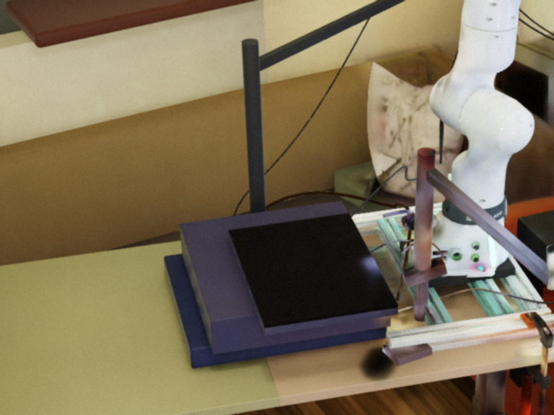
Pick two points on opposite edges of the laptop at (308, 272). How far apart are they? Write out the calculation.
Actual size ≈ 26.4 cm
Edges: (245, 282), (375, 262)
Size in pixels = √((375 - 245)² + (282 - 262)²) = 132 px
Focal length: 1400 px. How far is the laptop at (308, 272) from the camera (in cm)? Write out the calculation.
Distance from the camera = focal length × actual size / size in pixels = 1400 × 26.4 / 132 = 280.0 cm
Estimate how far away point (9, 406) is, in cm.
267.8
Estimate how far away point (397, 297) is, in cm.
280.6
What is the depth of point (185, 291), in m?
2.914
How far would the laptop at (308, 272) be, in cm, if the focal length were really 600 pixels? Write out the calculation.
Distance from the camera = focal length × actual size / size in pixels = 600 × 26.4 / 132 = 120.0 cm
